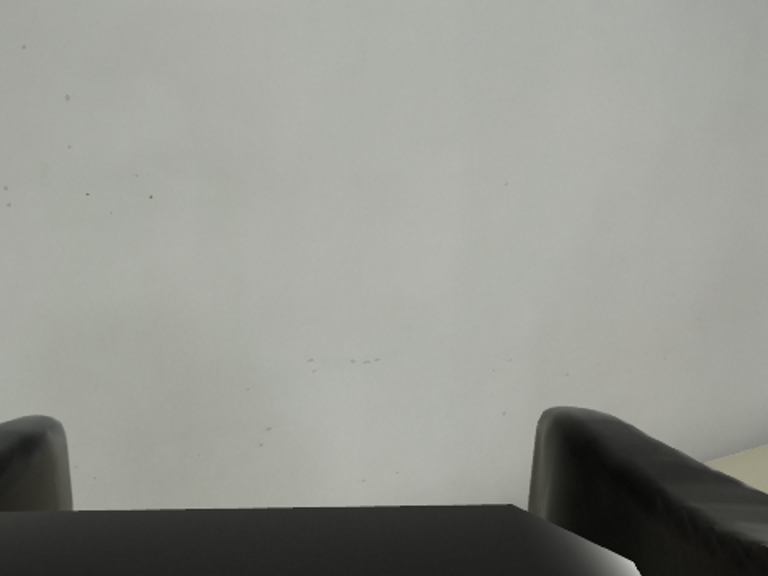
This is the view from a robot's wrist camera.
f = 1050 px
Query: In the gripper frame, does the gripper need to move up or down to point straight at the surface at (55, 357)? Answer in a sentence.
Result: To aim directly at the surface at (55, 357), the end effector must shift, in its own frame, down.
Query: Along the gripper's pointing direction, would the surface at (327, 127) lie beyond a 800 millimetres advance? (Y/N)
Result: N.
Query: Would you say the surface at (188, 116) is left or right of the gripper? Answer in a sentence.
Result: To bring the tool in line with the surface at (188, 116), nudge it left.
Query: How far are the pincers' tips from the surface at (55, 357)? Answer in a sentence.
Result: Measured at the fingertips, my distance to the surface at (55, 357) is 434 millimetres.
